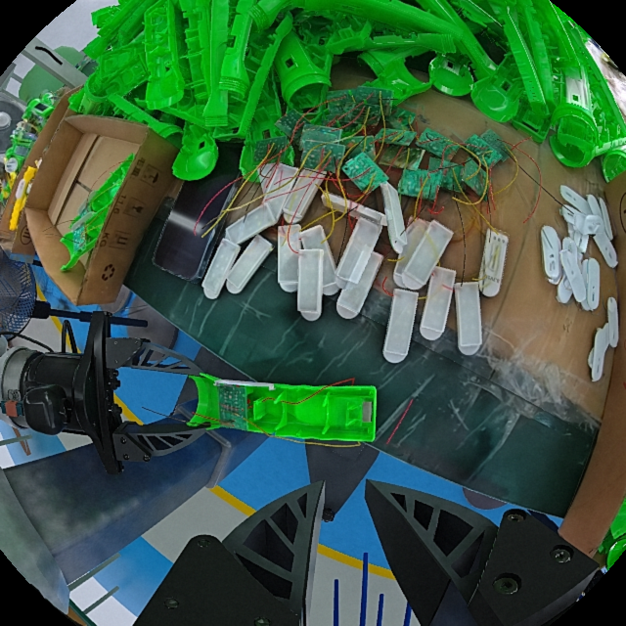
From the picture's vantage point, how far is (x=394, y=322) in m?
0.205

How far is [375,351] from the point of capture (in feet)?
0.709

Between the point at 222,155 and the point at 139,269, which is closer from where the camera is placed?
the point at 222,155

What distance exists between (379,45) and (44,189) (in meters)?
0.663

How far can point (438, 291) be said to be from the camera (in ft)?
0.648

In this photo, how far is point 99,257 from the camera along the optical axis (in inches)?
8.53

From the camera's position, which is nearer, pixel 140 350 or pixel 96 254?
pixel 140 350

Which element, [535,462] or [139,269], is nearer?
[535,462]

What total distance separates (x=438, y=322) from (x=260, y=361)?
0.155 metres

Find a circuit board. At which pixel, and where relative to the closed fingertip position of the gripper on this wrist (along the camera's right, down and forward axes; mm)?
[505,152], offset (169, -235, 82)

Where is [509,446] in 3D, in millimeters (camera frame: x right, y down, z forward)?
(181, 123, 182)

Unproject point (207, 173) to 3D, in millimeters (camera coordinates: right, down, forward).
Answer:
(-108, -143, 237)

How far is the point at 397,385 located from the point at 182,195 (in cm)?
28.8

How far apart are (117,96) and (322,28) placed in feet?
0.928

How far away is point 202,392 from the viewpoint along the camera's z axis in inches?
9.25

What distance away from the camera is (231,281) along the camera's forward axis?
0.785 ft

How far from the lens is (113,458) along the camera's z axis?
0.169 m

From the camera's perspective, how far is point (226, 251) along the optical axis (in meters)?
0.235
